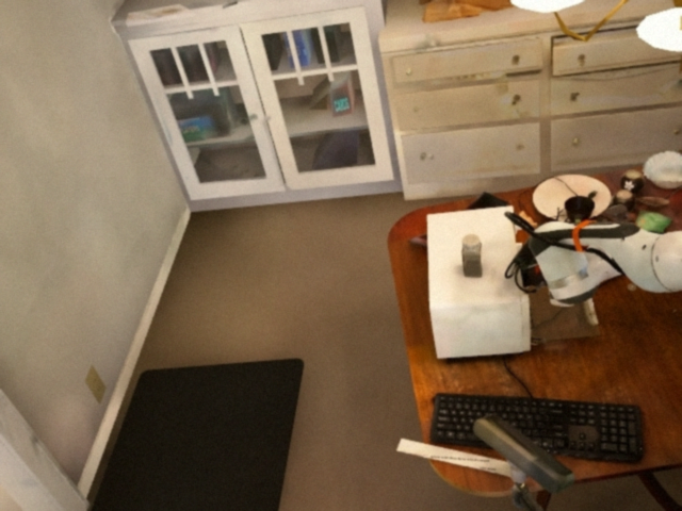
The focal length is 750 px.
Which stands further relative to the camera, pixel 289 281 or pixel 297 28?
pixel 289 281

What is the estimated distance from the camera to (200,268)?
3.572 meters

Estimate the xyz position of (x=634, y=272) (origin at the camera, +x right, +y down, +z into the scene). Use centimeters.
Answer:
(55.7, 3.1, 141.6)

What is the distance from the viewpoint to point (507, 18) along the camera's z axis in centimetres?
302.3

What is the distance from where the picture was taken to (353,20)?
3.140m

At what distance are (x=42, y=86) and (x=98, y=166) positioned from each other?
1.435ft

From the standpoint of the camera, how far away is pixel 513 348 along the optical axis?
1.809 m

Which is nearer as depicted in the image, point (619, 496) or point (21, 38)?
point (619, 496)

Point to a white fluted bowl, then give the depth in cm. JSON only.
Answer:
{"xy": [669, 169], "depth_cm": 226.0}

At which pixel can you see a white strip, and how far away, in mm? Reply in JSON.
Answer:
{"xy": [487, 464], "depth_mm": 1633}

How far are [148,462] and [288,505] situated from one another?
1.921ft

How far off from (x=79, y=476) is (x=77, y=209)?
0.985 meters

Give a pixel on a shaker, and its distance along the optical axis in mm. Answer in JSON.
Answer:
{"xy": [471, 263], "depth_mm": 1758}

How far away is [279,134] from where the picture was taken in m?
3.553

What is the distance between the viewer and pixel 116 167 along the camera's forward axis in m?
3.163

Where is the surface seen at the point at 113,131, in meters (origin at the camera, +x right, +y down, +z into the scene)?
(-0.964, -0.526, 3.160)

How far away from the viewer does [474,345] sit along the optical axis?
1.808 m

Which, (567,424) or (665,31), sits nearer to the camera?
(665,31)

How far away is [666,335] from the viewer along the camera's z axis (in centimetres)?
180.7

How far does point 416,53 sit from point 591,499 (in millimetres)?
1866
